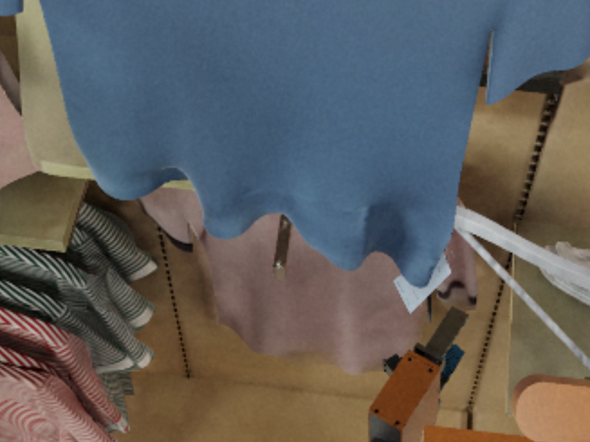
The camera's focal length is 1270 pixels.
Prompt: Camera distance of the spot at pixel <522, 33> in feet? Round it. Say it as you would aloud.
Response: Three feet.

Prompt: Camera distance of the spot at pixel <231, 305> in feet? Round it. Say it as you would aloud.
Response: Seven feet.

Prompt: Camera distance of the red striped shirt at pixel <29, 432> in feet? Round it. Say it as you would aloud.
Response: Seven feet.

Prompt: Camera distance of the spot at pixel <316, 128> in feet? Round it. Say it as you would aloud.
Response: Four feet.

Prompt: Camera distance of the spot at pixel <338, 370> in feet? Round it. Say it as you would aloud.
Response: Eight feet.

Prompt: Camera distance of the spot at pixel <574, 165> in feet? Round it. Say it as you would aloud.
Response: Six feet.

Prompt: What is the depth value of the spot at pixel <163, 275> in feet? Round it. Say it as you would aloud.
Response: Eight feet.

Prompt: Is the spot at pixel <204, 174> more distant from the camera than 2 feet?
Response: Yep.

